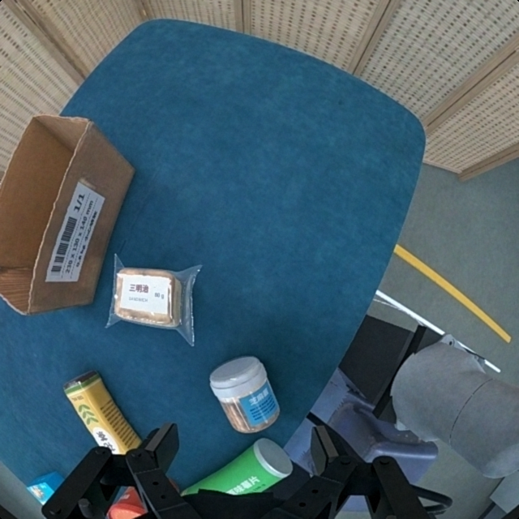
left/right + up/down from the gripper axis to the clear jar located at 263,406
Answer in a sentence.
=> The alignment correction needed for the clear jar located at 263,406 in the gripper's own frame is 1.4 cm right and 5.0 cm down.
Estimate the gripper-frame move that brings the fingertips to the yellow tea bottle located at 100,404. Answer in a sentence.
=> In the end effector's own frame, reaching the yellow tea bottle located at 100,404 takes a move of 23.8 cm left, 9.0 cm down and 17.1 cm forward.
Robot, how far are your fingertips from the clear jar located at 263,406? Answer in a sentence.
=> The distance separating the clear jar located at 263,406 from the fingertips is 15.7 cm.
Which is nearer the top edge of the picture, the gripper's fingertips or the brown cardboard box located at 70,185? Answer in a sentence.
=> The brown cardboard box located at 70,185 is nearer the top of the picture than the gripper's fingertips.
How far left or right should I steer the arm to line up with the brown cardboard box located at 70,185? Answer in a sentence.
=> To line the gripper up with the brown cardboard box located at 70,185, it needs to move 20.4 cm left.
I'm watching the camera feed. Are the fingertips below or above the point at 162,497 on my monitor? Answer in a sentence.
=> In the camera image, the fingertips are above the point at 162,497.
